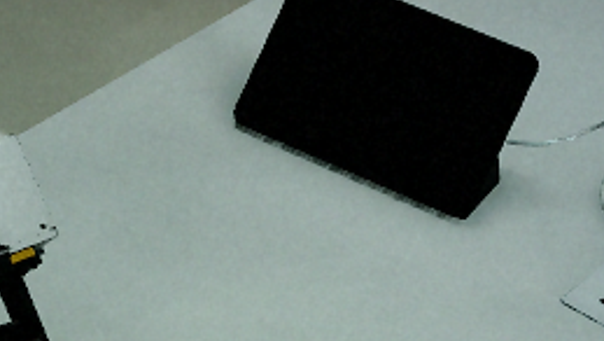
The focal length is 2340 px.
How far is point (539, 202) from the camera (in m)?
1.996
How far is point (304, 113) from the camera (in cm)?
201.4
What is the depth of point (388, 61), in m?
1.994
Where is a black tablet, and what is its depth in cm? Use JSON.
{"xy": [444, 82], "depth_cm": 197.6}
